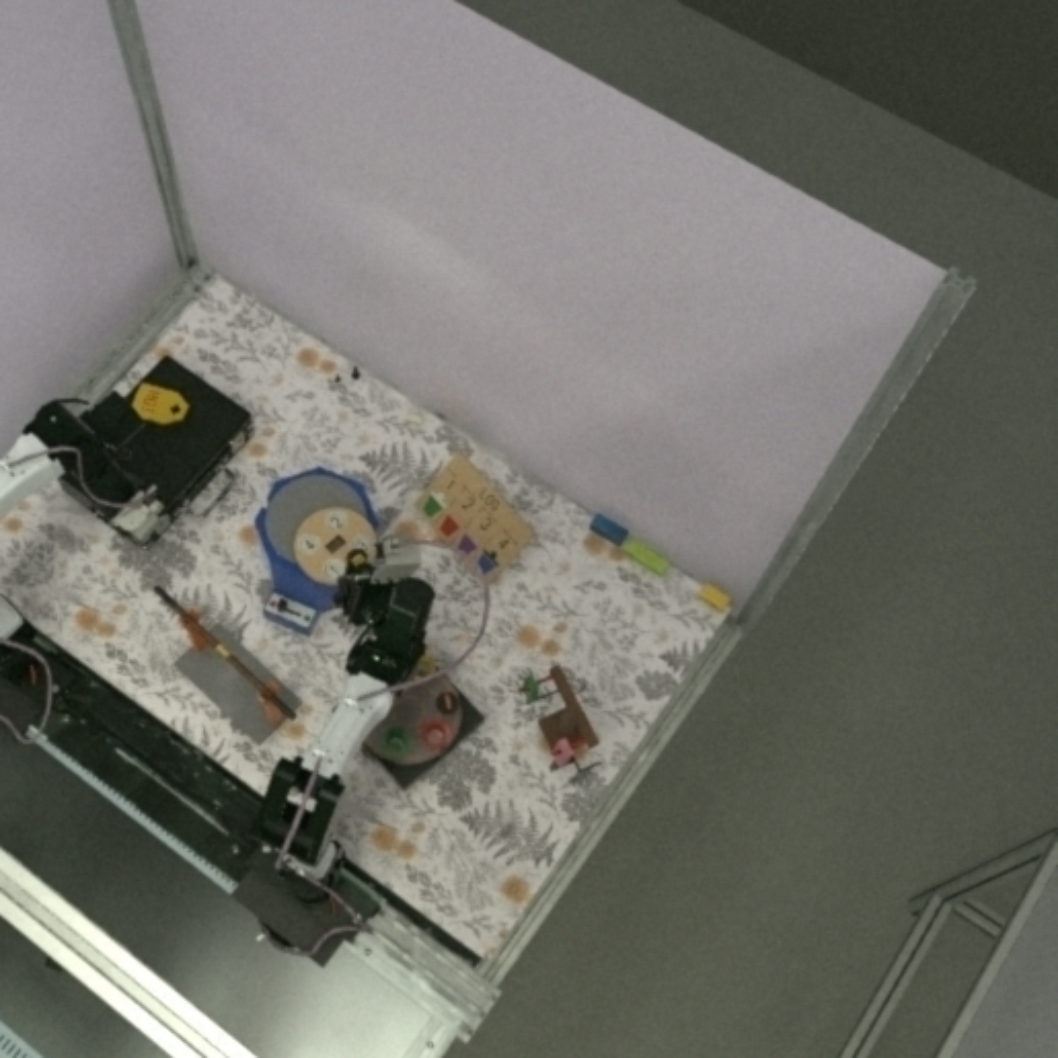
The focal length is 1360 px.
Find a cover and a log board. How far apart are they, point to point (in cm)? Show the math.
Cover: at (282, 539), depth ≈ 213.3 cm
Log board: at (471, 494), depth ≈ 226.4 cm
Difference in the image plane ≈ 31.4 cm
Depth difference = 226.4 - 213.3 = 13.1 cm
Total distance = √(difference in the image plane² + depth difference²) = √(31.4² + 13.1²) = 34.0 cm
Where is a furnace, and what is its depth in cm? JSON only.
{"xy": [292, 588], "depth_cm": 219.0}
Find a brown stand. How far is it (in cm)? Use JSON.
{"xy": [570, 722], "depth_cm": 208.6}
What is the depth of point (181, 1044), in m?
1.048
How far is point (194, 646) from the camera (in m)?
2.202
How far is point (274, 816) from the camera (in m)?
1.691
